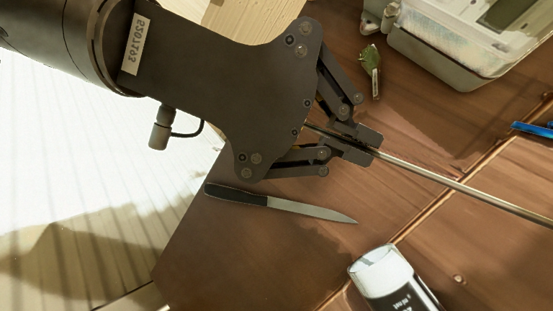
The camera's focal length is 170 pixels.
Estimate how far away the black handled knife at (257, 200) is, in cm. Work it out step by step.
Actual size ~ 22.5 cm
Opposite edges: (203, 188), (357, 222)
Size in pixels = sqrt((357 - 203)**2 + (222 - 188)**2) = 158 px
Depth = focal length * actual size / size in pixels = 170 * 22.5 / 158 = 24.2 cm
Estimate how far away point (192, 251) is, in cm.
32.0
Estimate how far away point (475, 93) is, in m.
0.16
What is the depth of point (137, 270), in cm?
45.0
